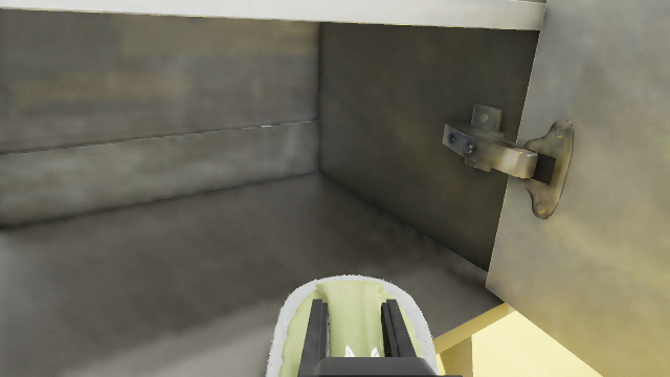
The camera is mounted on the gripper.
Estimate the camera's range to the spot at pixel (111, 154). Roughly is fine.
I'd say 39 cm.
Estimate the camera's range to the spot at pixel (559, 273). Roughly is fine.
I'd say 25 cm.
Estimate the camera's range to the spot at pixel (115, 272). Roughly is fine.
I'd say 31 cm.
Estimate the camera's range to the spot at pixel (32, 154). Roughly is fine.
I'd say 36 cm.
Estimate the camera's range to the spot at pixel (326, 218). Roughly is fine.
I'd say 41 cm.
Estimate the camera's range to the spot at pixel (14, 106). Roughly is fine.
I'd say 34 cm.
